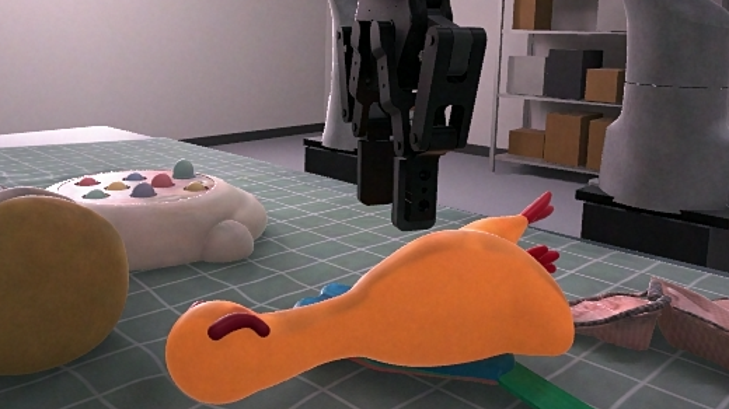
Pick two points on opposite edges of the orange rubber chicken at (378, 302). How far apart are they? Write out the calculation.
True size ≈ 20.1 cm
Endpoints: (168, 338), (549, 274)
Size in pixels = √((549 − 168)² + (338 − 274)²) = 386 px
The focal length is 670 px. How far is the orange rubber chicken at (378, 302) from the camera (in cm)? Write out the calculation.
Depth = focal length × true size / size in pixels = 670 × 20.1 / 386 = 34.9 cm
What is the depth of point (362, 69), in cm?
36.2
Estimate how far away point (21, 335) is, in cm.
34.7
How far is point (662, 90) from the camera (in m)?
0.748
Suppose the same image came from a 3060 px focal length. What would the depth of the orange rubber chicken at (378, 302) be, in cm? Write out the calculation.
Depth = focal length × true size / size in pixels = 3060 × 20.1 / 386 = 159.3 cm
